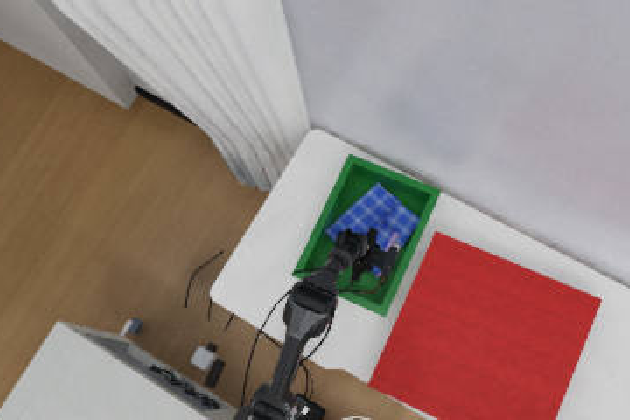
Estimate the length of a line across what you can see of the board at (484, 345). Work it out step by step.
Real span: about 45.2 cm
Opposite edges: (400, 310), (570, 382)
Span in the image = sqrt((570 - 400)^2 + (382 - 310)^2) = 185 px
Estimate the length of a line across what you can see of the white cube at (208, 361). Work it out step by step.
Real span: about 14.7 cm
Opposite edges: (199, 346), (219, 377)
Span in the image = sqrt((219 - 199)^2 + (377 - 346)^2) = 37 px
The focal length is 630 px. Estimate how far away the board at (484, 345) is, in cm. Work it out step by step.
Distance = focal length * real span / span in the image = 630 * 45.2 / 185 = 153.9 cm
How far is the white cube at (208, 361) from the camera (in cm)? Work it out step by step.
Distance = focal length * real span / span in the image = 630 * 14.7 / 37 = 250.3 cm
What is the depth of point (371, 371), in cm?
170.7
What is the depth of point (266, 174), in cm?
240.2
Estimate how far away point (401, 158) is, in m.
1.78
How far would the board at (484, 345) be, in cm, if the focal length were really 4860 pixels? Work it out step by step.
Distance = focal length * real span / span in the image = 4860 * 45.2 / 185 = 1187.4 cm
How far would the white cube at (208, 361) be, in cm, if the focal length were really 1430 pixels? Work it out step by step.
Distance = focal length * real span / span in the image = 1430 * 14.7 / 37 = 568.1 cm
